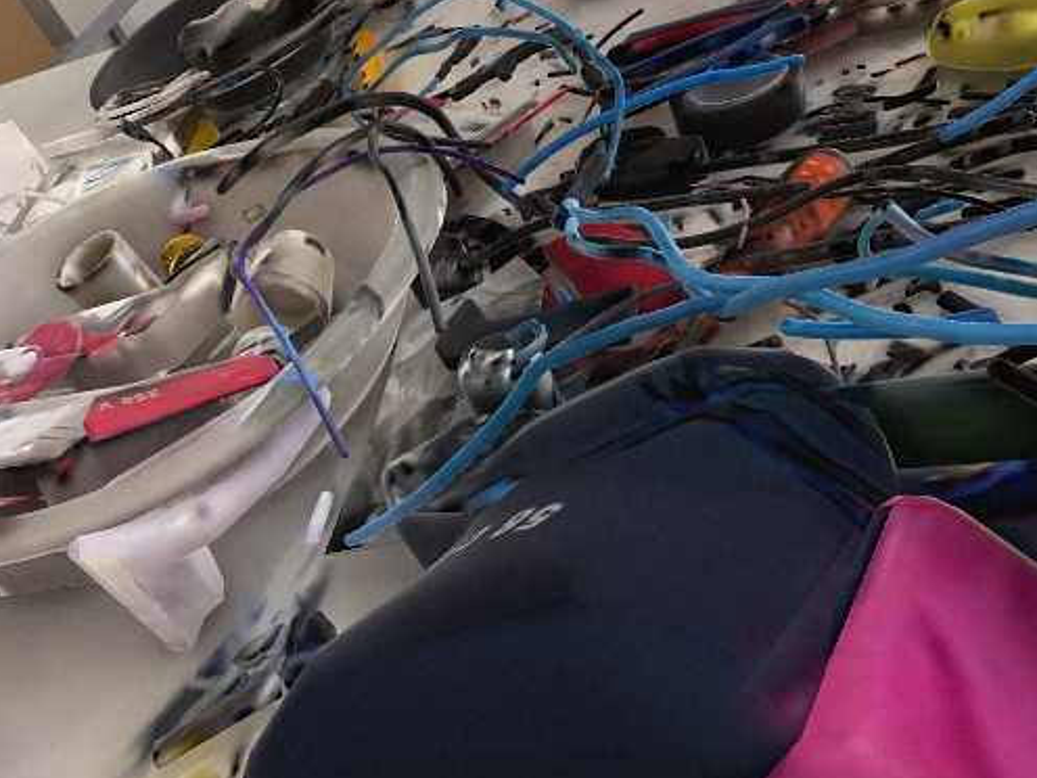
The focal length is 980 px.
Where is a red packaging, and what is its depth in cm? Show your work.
Pixel: (99, 421)
Edges: (81, 423), (273, 359)
Span in the image = √((273 − 81)² + (423 − 359)²) = 202 px
True span ≈ 7.3 cm
Distance = focal length × true span / span in the image = 980 × 7.3 / 202 = 35.4 cm
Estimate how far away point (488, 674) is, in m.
0.15
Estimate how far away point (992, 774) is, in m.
0.12
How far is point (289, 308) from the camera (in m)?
0.46
